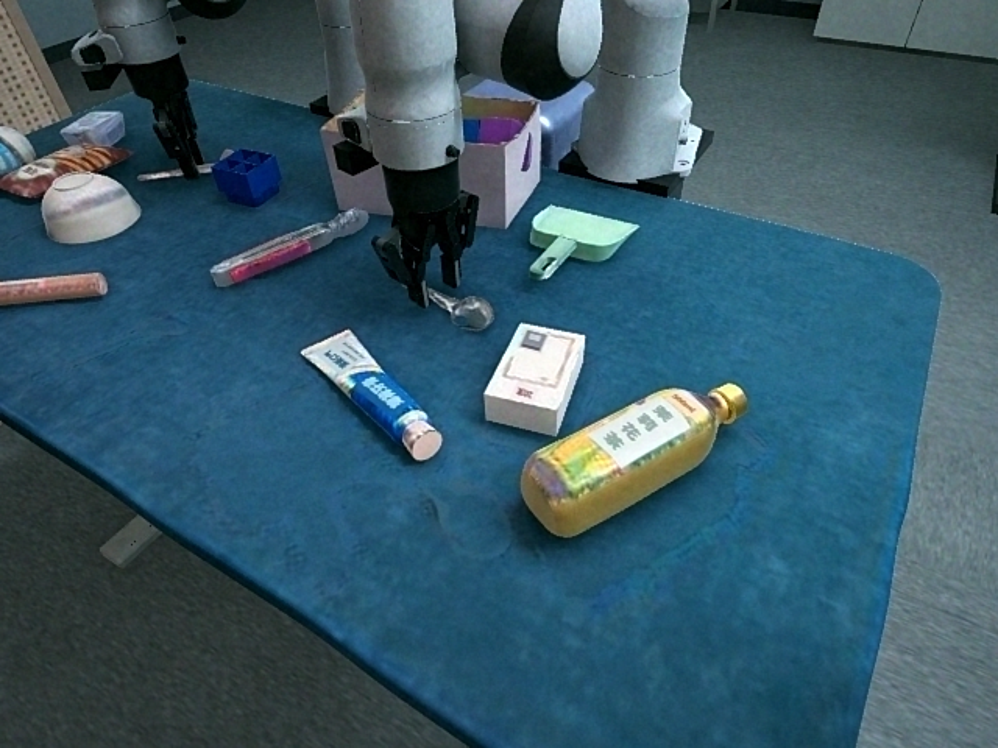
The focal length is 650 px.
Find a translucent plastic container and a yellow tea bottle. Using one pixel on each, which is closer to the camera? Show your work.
Translucent plastic container: at (86, 128), depth ≈ 106.3 cm
Yellow tea bottle: at (630, 462), depth ≈ 50.3 cm
Depths: 50.3 < 106.3
Closer: yellow tea bottle
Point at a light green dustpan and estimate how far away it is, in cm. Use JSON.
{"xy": [596, 237], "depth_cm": 84.3}
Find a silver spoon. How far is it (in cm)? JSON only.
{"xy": [484, 312], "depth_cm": 72.9}
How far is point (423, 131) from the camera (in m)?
0.575
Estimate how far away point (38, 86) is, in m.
1.532
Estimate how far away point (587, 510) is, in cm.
49.3
